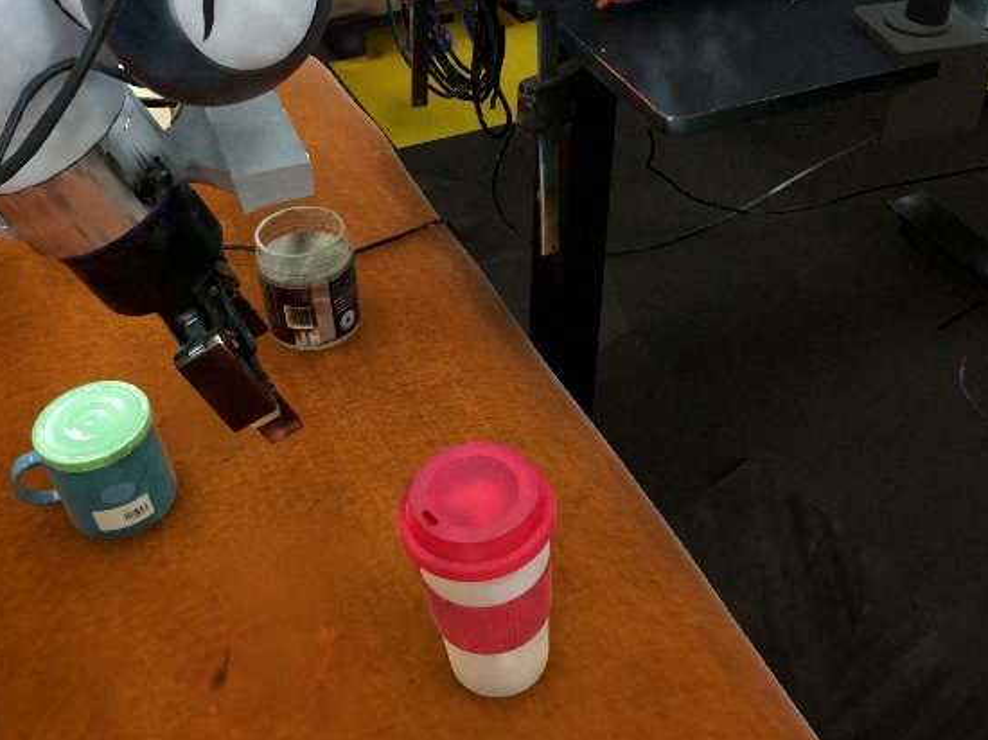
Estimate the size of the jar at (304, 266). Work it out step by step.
Real span ≈ 13.0 cm
Edges: (296, 206), (317, 350)
Span in the image = √((317 − 296)² + (350 − 206)²) = 146 px
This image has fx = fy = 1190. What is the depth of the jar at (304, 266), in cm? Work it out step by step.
Depth = focal length × real span / span in the image = 1190 × 13.0 / 146 = 106.0 cm
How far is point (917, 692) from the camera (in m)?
1.334
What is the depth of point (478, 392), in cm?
105.0
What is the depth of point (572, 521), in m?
0.937
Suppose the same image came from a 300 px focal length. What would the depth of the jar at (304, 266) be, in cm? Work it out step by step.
Depth = focal length × real span / span in the image = 300 × 13.0 / 146 = 26.7 cm
